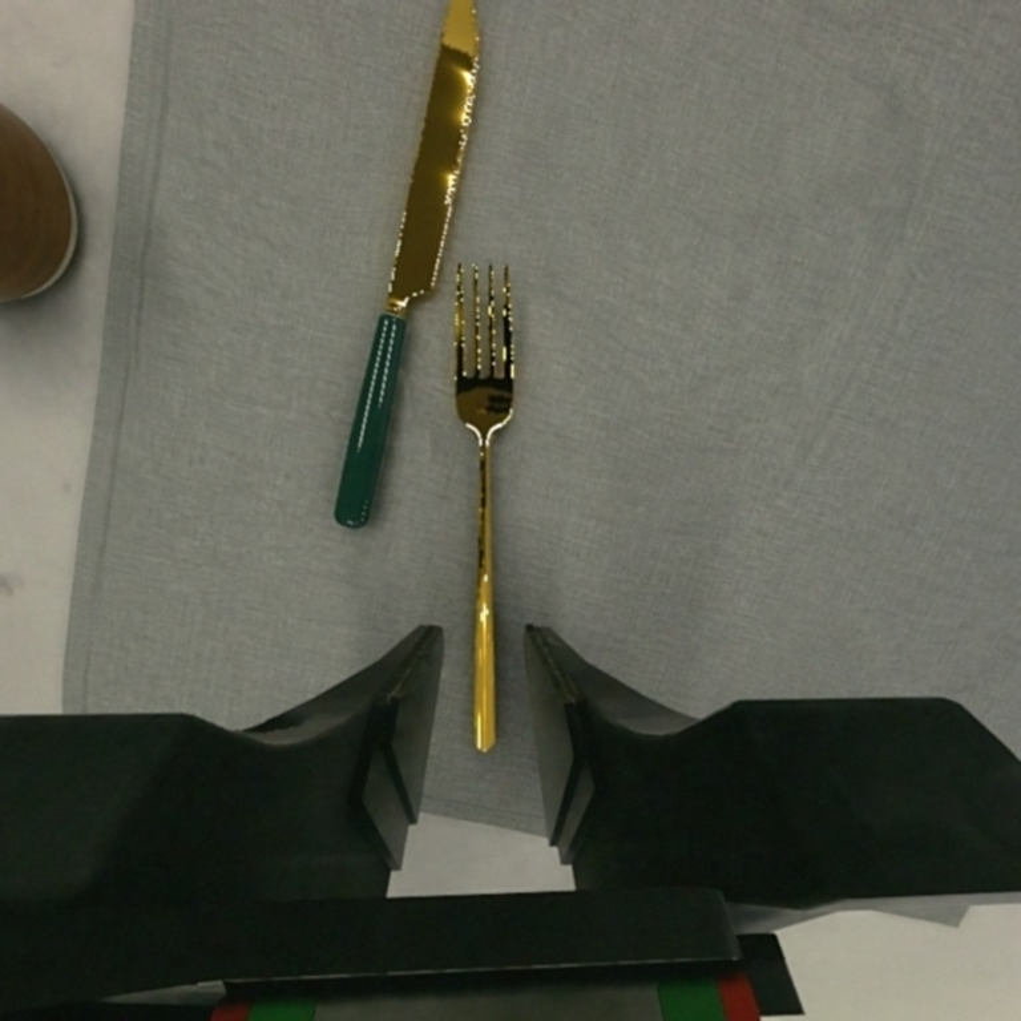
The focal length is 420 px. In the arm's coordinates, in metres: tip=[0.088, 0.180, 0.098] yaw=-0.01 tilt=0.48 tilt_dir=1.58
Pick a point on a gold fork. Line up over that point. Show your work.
Gold fork: pixel (483, 415)
Spot straight below the gripper: (486, 577)
Offset right in the image ≈ -0.002 m
Offset up in the image ≈ 0.069 m
Image right, in the arm's axes = (cos(yaw), sin(yaw)) = (cos(-0.01), sin(-0.01)) = (1.000, -0.010)
Image up, in the arm's axes = (-sin(yaw), cos(yaw)) = (0.010, 1.000)
Move = offset right × image right + offset up × image up = -0.002 × (1.000, -0.010) + 0.069 × (0.010, 1.000) = (-0.001, 0.069) m
Goal = tip + move = (0.088, 0.180) + (-0.001, 0.069) = (0.087, 0.249) m
Distance to move = √((-0.001)² + 0.069²) = 0.069 m
Already lined up (within 0.02 m)? 0.069 ≥ 0.02, so no
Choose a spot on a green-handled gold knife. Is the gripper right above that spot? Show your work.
Green-handled gold knife: pixel (457, 83)
Spot straight below the gripper: (486, 577)
Offset right in the image ≈ -0.012 m
Offset up in the image ≈ 0.181 m
Image right, in the arm's axes = (cos(yaw), sin(yaw)) = (cos(-0.01), sin(-0.01)) = (1.000, -0.010)
Image up, in the arm's axes = (-sin(yaw), cos(yaw)) = (0.010, 1.000)
Move = offset right × image right + offset up × image up = -0.012 × (1.000, -0.010) + 0.181 × (0.010, 1.000) = (-0.010, 0.181) m
Goal = tip + move = (0.088, 0.180) + (-0.010, 0.181) = (0.078, 0.361) m
Distance to move = √((-0.010)² + 0.181²) = 0.181 m
Lined up (within 0.02 m)? 0.181 ≥ 0.02, so no
